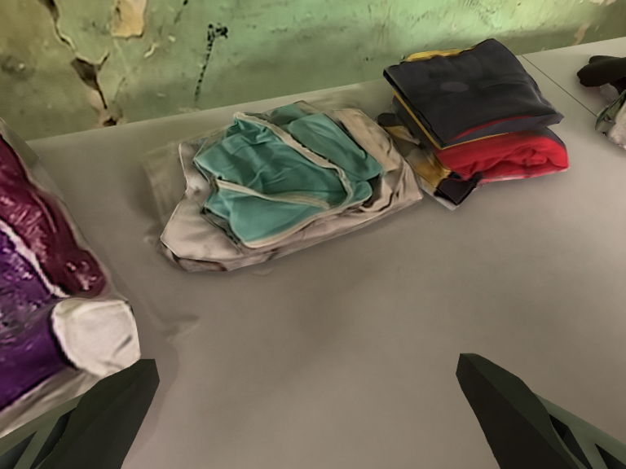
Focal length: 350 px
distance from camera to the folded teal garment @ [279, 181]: 33 cm
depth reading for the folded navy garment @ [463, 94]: 38 cm
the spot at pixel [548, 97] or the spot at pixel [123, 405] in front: The spot at pixel [123, 405]
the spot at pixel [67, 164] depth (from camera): 37 cm
